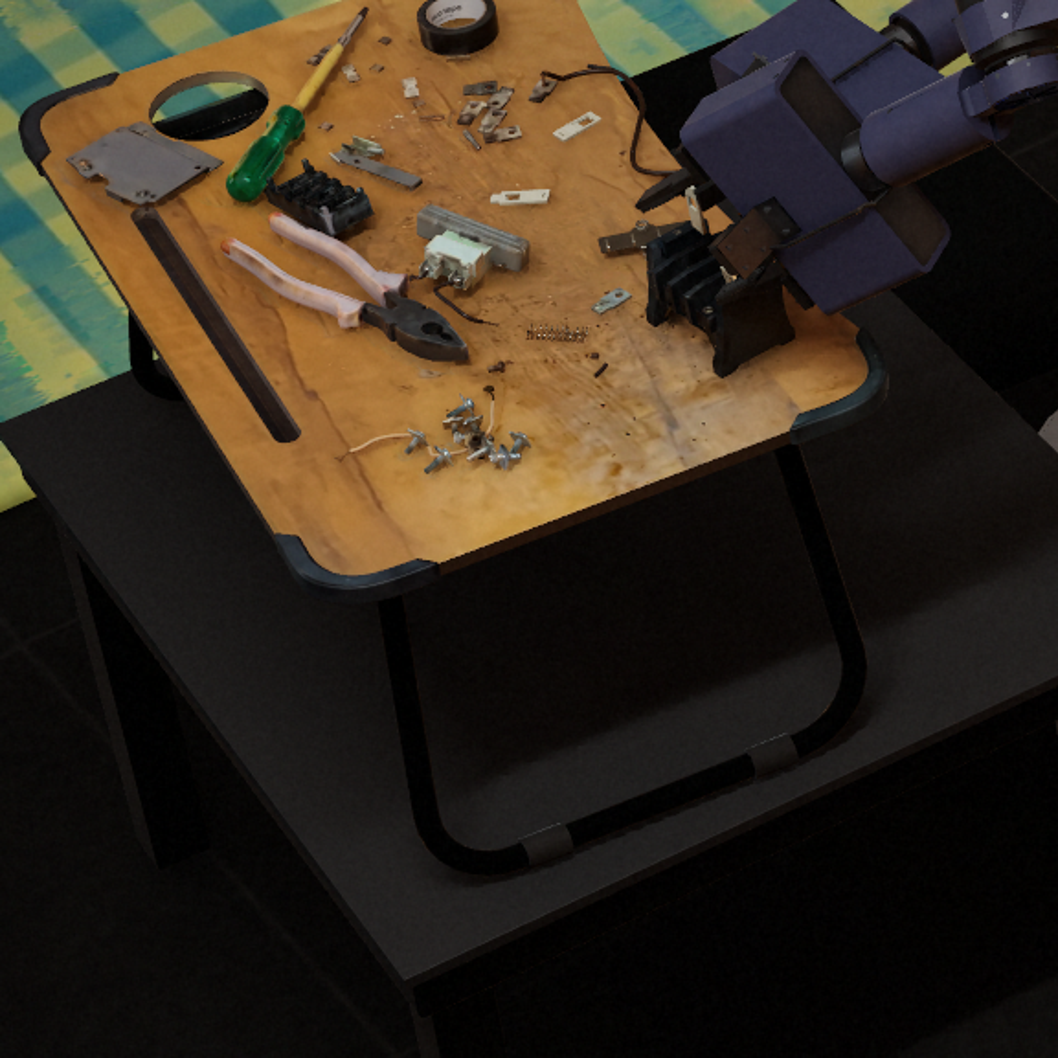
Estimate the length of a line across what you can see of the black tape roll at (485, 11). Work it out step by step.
Physical size ~ 5.5 cm
Edge pixels: (418, 27), (499, 27)
Size in the image = 499 - 418 = 81 px
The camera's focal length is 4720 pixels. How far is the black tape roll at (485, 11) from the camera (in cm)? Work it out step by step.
Depth = focal length * physical size / size in the image = 4720 * 5.5 / 81 = 320.5 cm
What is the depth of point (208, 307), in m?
3.060
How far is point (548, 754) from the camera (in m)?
3.110
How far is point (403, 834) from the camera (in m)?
3.062
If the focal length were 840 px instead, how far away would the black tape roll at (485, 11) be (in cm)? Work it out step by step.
Depth = focal length * physical size / size in the image = 840 * 5.5 / 81 = 57.0 cm
